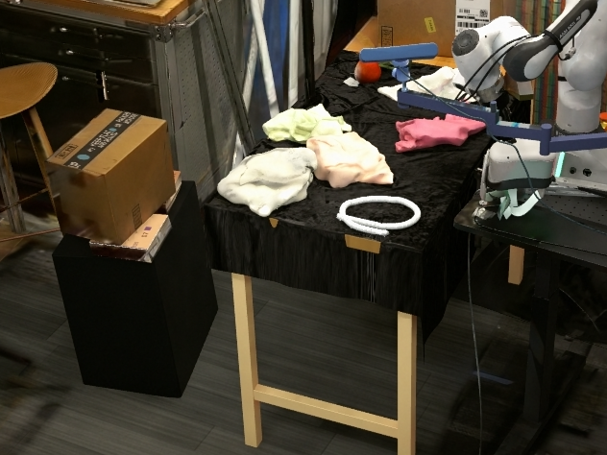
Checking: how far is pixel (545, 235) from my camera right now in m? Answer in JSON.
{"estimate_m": 3.62}
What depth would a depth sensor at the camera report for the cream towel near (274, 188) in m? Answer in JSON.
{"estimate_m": 3.76}
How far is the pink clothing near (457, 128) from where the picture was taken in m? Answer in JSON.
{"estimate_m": 3.96}
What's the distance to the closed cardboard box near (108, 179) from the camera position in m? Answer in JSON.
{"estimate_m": 4.09}
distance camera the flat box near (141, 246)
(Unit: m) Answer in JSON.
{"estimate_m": 4.21}
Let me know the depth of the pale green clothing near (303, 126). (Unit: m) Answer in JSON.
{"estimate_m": 4.01}
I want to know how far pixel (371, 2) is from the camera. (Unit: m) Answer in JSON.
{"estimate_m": 4.82}
